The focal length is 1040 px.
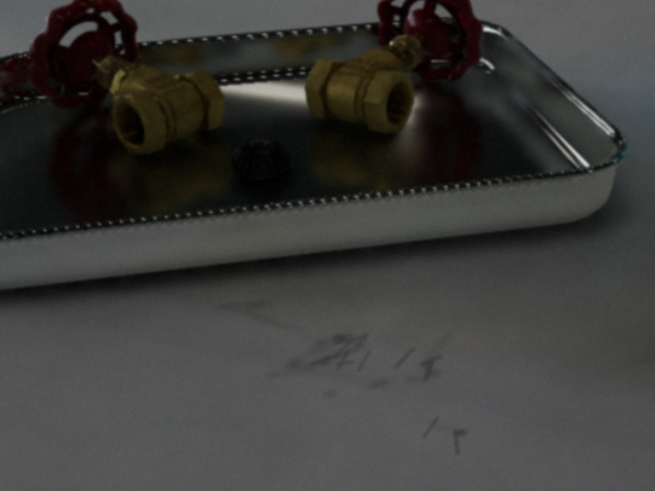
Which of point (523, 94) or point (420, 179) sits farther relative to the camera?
point (523, 94)

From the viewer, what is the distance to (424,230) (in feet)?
1.058

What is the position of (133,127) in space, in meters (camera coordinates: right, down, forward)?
(-0.074, -0.045, 0.394)

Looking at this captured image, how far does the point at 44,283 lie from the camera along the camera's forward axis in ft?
1.022

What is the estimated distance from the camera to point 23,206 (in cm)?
35.7

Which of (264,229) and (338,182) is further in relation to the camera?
(338,182)

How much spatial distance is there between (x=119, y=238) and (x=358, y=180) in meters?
0.095

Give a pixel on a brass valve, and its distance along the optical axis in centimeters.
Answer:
(145, 107), 37.6 centimeters

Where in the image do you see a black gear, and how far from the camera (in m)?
(264, 165), 0.364 m

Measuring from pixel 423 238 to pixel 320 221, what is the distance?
0.035 meters

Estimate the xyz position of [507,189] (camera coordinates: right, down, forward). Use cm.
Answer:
(5.6, -1.8, 31.9)

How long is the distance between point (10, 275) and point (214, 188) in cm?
8.4

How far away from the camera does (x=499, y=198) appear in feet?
1.053

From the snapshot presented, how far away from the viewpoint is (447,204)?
0.319m

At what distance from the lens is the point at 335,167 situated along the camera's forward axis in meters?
0.375

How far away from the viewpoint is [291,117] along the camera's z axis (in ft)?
1.373

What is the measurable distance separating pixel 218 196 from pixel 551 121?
5.22 inches

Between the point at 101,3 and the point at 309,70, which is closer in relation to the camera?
the point at 101,3

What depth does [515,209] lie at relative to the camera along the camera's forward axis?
324 mm
